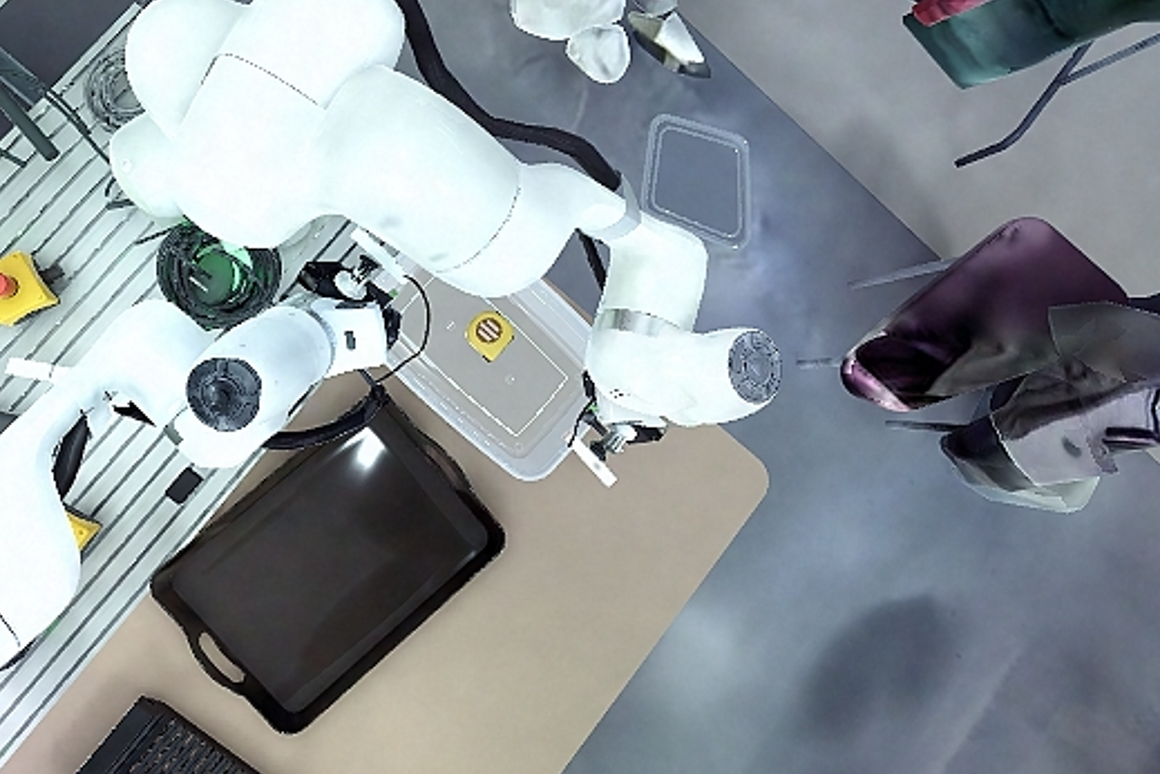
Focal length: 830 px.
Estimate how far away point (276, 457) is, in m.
1.107
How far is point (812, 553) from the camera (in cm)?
219.1
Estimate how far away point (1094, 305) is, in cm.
150.0
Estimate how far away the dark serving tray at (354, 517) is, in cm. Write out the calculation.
Real span ≈ 28.4 cm
Edge pixels: (260, 483), (397, 646)
Apparent span = √((397 − 260)² + (646 − 483)²) = 213 px
Depth = focal length × real span / apparent span = 830 × 28.4 / 213 = 110.7 cm
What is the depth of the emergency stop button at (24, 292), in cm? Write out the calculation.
Real span ≈ 8.7 cm
Edge pixels: (6, 255), (36, 314)
Apparent span = √((36 − 6)² + (314 − 255)²) = 66 px
Depth = focal length × real span / apparent span = 830 × 8.7 / 66 = 109.4 cm
